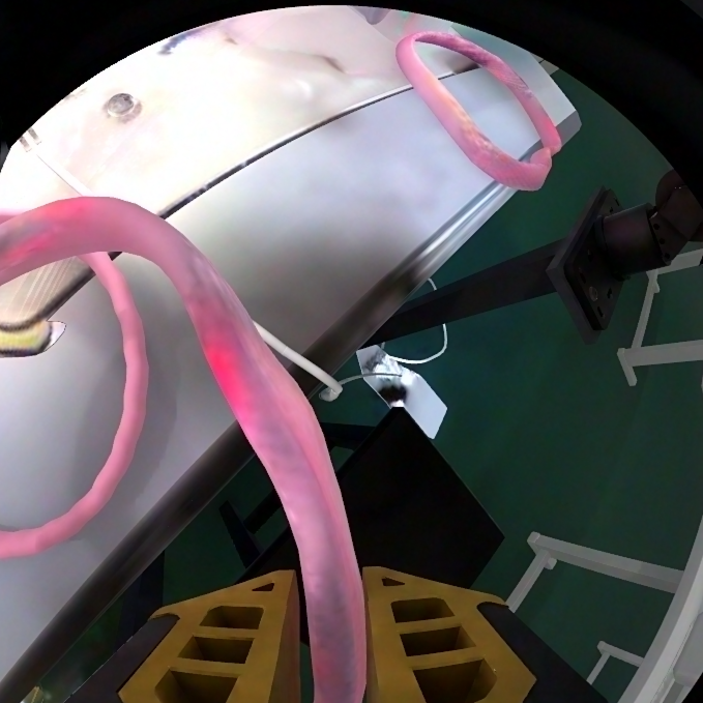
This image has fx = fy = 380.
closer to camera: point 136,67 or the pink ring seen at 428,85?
Looks like point 136,67.
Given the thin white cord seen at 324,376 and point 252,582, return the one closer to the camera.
Pretty sure it's point 252,582.
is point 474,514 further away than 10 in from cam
Yes.
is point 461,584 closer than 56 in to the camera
Yes.
